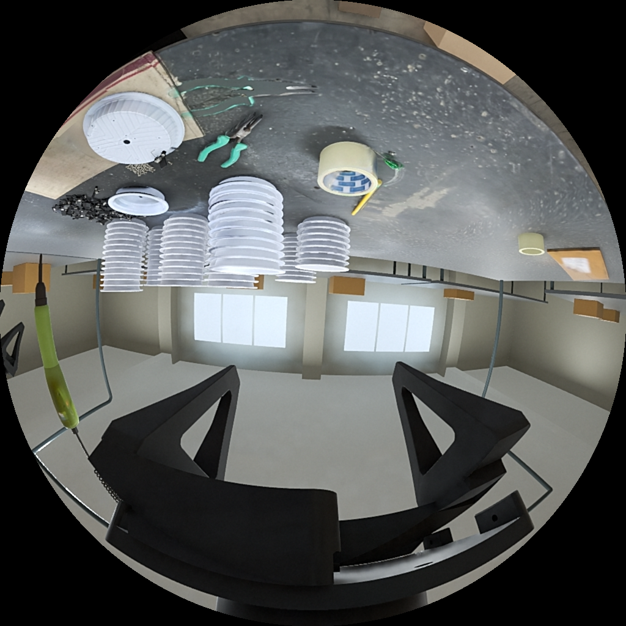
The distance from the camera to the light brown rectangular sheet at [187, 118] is 0.172 metres.
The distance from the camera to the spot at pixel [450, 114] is 0.145 metres.
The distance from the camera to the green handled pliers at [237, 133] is 0.221 metres.
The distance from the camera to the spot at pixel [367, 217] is 0.604 metres.
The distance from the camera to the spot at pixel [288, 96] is 0.165 metres.
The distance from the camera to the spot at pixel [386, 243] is 0.897 metres.
